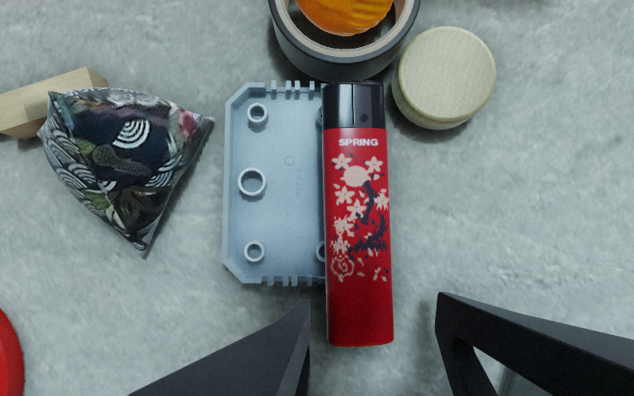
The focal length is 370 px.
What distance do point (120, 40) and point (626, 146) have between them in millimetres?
185

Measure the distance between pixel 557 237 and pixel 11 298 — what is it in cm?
19.2

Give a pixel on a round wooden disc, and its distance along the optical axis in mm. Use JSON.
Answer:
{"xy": [437, 66], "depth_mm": 121}

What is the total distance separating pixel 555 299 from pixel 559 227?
1.00 inches

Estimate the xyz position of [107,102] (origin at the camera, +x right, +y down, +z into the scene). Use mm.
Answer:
(-55, -25, 99)

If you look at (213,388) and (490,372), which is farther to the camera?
(490,372)

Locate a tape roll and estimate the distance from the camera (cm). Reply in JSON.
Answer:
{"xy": [380, 54], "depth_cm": 11.6}

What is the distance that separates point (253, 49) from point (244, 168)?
4.4cm

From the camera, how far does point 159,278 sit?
131mm

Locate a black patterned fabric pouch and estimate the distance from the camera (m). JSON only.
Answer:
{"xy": [139, 147], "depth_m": 0.104}

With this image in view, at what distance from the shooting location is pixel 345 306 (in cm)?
11.1

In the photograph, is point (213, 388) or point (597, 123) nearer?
point (213, 388)

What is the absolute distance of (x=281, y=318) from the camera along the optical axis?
0.293 feet

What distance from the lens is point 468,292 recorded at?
5.12 inches

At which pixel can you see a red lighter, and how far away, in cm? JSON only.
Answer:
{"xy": [365, 133], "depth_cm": 11.4}

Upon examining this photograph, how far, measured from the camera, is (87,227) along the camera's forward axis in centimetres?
13.2

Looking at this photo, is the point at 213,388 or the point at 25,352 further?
the point at 25,352

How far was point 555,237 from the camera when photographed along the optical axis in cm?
13.1

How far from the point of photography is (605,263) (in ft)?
0.429

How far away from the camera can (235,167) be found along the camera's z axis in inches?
5.13

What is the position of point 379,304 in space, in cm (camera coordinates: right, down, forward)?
(1.9, 3.2, 11.2)
